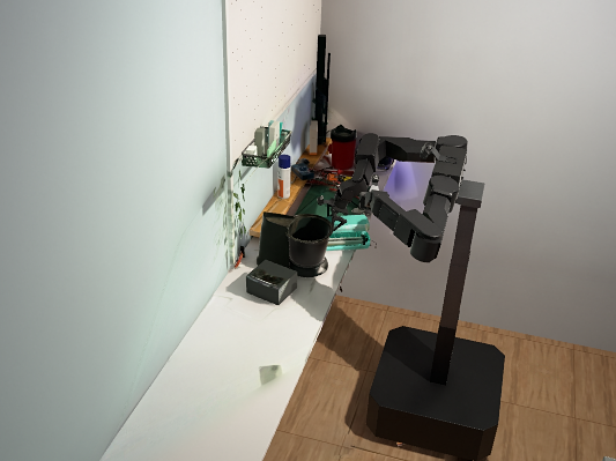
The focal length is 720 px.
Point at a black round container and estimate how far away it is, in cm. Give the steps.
Pixel: (311, 227)
Edges: (297, 264), (314, 214)
Apparent size = sqrt((314 - 297)^2 + (264 - 214)^2) = 53 px
True size: about 22.4 cm
Distance = focal length * true size / apparent size = 720 * 22.4 / 53 = 304.3 cm
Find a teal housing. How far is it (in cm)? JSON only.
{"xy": [361, 223], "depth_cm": 310.6}
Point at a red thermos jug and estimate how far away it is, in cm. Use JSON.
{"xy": [341, 146], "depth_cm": 365.5}
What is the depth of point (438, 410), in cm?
332.6
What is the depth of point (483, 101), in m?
3.569
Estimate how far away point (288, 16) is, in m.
3.067
